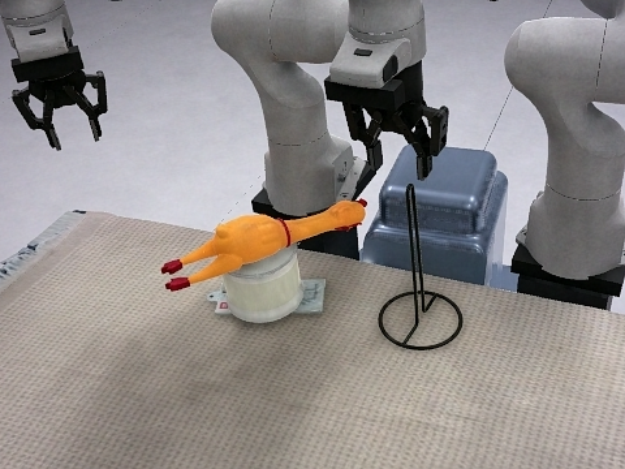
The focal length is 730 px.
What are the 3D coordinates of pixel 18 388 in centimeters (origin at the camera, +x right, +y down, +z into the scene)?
(-43.8, 23.0, 109.0)

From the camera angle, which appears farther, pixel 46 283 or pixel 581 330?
pixel 46 283

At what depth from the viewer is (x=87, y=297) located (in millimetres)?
1243

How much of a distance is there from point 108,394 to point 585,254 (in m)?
0.746

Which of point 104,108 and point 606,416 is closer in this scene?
point 606,416

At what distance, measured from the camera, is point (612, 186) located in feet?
3.439

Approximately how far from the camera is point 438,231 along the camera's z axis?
135.7 centimetres

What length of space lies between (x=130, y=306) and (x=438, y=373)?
52.1cm

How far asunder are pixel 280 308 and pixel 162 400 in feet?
0.744

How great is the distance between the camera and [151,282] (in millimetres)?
1260

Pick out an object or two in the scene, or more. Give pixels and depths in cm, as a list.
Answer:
- orange rubber chicken (251,233): 106.2 cm
- flat package (311,295): 118.0 cm
- black toilet paper stand (458,312): 111.8 cm

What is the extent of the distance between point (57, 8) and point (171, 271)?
40.1 centimetres

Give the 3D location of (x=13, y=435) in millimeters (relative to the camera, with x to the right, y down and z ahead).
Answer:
(-417, 281, 1020)

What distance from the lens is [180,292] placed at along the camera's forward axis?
4.035 feet

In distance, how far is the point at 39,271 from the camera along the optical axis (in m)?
1.315

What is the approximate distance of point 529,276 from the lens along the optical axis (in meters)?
1.177

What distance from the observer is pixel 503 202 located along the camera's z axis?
1.468 metres

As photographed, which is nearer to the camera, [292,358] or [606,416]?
[606,416]
